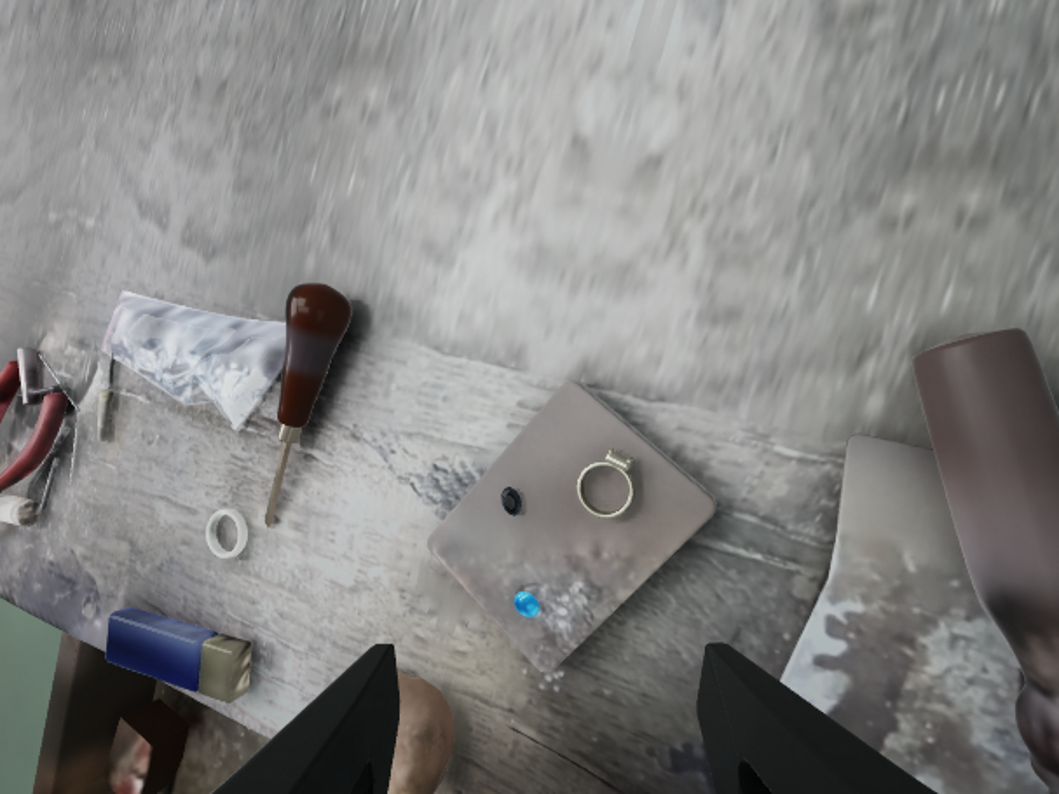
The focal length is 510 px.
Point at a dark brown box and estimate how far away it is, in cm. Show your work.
Position in the image: (135, 758)
Opposite edges: (117, 726), (172, 778)
Apparent size = √((172 - 117)² + (778 - 726)²) = 76 px
Physical size ≈ 5.5 cm
Depth = focal length × physical size / apparent size = 510 × 5.5 / 76 = 36.9 cm
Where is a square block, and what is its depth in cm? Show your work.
Position in the image: (609, 555)
Opposite edges: (480, 606), (648, 439)
Apparent size = √((648 - 480)² + (606 - 439)²) = 237 px
Physical size ≈ 7.8 cm
Depth = focal length × physical size / apparent size = 510 × 7.8 / 237 = 16.8 cm
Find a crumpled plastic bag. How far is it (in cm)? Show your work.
Position in the image: (157, 346)
Opposite edges: (182, 404), (201, 310)
Apparent size = √((201 - 182)² + (404 - 310)²) = 96 px
Physical size ≈ 4.5 cm
Depth = focal length × physical size / apparent size = 510 × 4.5 / 96 = 23.9 cm
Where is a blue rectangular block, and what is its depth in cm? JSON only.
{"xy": [210, 672], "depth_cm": 21.6}
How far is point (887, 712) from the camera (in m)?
0.139
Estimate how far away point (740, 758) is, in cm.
6.6
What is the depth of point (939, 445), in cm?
12.6
